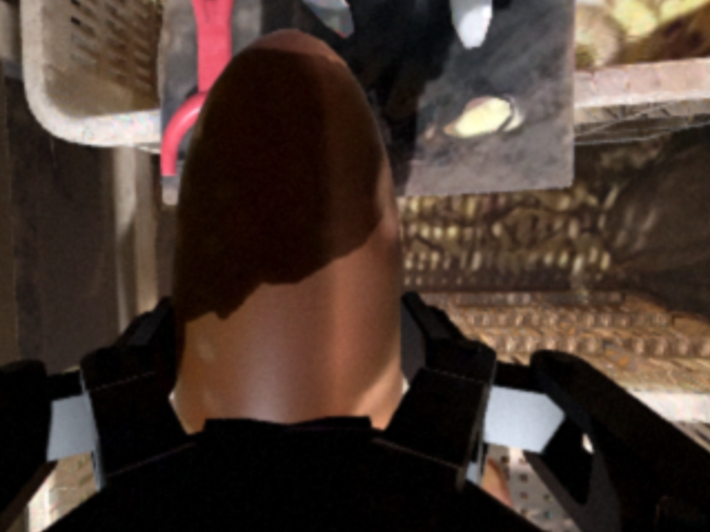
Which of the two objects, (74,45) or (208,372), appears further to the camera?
(74,45)

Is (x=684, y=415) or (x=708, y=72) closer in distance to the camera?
(x=708, y=72)

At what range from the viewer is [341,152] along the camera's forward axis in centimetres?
11.9

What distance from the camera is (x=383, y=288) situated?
133mm

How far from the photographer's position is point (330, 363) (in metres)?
0.125

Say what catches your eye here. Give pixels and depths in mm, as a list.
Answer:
- cream basket (76,92): 280 mm

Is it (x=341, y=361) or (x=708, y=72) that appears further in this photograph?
(x=708, y=72)

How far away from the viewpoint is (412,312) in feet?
0.436

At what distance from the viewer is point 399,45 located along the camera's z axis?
225 mm

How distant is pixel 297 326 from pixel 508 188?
15.7cm

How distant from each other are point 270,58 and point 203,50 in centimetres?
13.8

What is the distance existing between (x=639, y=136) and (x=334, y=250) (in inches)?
18.88

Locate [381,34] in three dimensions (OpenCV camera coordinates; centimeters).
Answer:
(1.3, -12.3, 22.5)

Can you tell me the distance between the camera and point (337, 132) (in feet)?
0.389

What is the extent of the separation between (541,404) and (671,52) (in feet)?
1.233

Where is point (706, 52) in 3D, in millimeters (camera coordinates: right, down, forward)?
(266, -167, 364)

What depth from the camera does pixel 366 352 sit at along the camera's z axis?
13.1cm

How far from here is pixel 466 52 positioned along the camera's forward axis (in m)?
0.224
